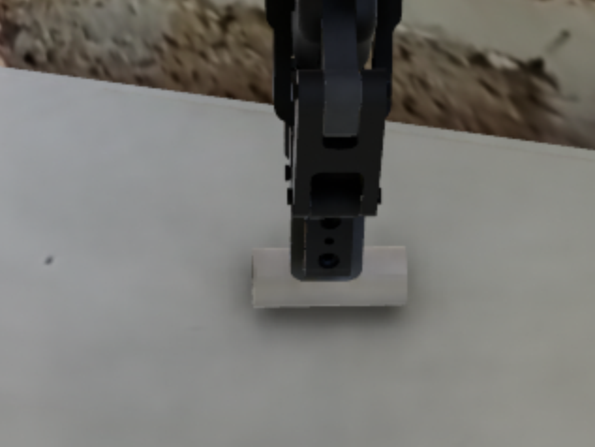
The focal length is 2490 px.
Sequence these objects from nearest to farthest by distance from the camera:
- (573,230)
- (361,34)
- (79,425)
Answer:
1. (361,34)
2. (79,425)
3. (573,230)

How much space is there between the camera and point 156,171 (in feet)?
2.86

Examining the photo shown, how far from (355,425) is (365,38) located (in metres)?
0.14

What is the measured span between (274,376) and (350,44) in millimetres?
152

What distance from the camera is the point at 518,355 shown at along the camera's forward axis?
80.7 cm

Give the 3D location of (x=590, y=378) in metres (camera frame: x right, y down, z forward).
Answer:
(0.094, 0.050, 0.799)

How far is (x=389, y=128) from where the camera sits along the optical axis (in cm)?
89.1

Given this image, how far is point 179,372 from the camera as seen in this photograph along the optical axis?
798 millimetres

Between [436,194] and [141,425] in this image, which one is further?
[436,194]

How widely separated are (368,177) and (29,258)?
0.18 m

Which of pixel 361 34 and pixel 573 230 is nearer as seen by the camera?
pixel 361 34

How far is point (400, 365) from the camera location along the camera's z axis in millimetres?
803

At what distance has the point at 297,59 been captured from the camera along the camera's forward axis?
2.362 feet

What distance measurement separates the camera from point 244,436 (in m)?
0.78

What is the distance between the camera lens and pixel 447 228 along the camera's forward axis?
852 mm

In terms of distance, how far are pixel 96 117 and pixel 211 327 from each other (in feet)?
0.38

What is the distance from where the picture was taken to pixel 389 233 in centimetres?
85.0

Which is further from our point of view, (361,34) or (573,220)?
(573,220)

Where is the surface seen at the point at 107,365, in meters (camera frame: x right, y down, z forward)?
(-0.061, 0.046, 0.801)

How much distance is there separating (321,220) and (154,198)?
0.433 ft

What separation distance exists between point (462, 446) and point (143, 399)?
10.2 cm

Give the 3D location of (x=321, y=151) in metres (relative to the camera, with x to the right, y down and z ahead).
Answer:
(0.007, -0.020, 0.691)

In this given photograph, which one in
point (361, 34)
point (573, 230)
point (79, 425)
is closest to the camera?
point (361, 34)
